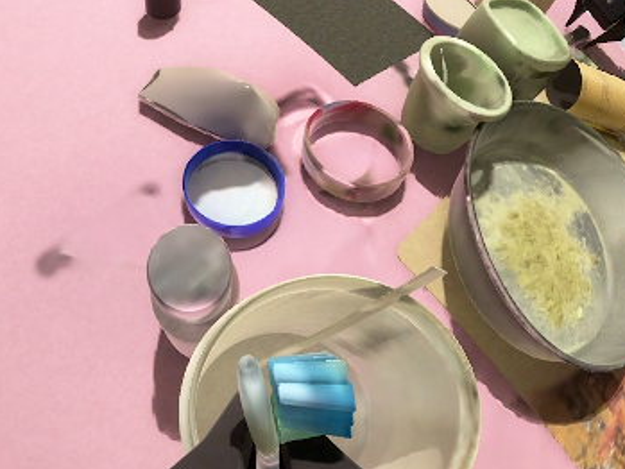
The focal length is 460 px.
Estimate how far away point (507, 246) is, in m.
0.333
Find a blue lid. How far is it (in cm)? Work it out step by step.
Pixel: (248, 194)
Opposite edges: (183, 188), (284, 188)
Size in pixels = 284 - 183 = 101 px
Actual size ≈ 7.3 cm
Distance from the camera = focal length · actual size / size in pixels = 460 · 7.3 / 101 = 33.2 cm
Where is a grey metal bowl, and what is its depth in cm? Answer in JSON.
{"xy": [538, 142], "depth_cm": 35.4}
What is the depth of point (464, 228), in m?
0.296
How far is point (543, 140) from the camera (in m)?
0.351
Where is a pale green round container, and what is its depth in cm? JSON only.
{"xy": [434, 110], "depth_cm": 31.3}
